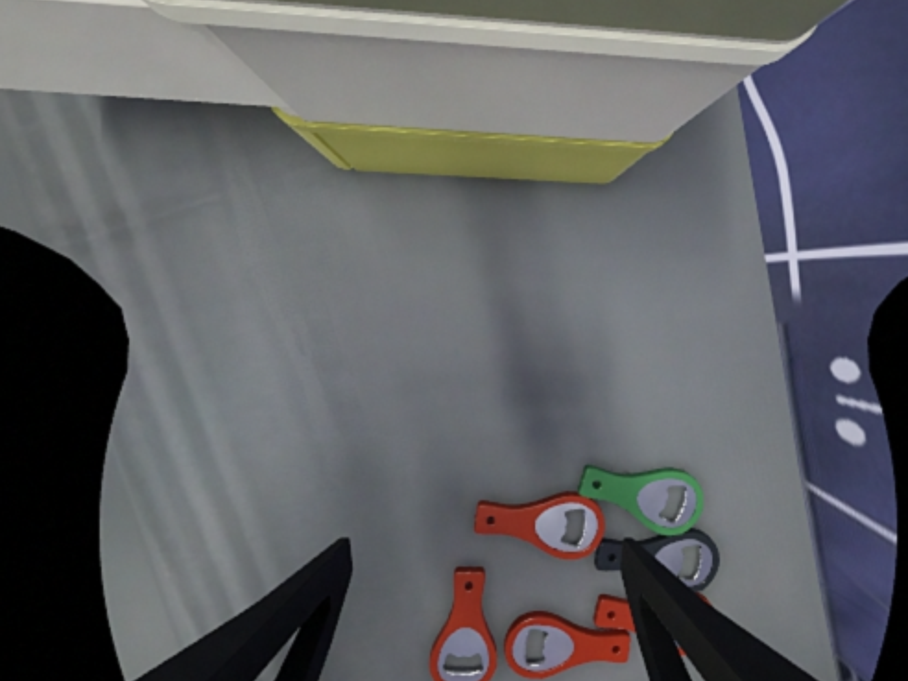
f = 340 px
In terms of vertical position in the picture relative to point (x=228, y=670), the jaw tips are further up.
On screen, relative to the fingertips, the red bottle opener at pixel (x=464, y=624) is lower.
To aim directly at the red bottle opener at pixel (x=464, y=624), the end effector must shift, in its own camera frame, down.
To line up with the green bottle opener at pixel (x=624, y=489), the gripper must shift right.
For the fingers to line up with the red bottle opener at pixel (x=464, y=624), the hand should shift 21 mm to the left.
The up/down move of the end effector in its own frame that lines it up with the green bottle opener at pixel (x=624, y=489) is 75 mm down.
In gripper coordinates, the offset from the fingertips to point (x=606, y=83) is 42 mm to the right, 156 mm up and 42 mm forward.
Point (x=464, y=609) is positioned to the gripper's left.
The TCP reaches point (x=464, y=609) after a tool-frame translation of 21 mm to the left, 158 mm down and 102 mm forward.
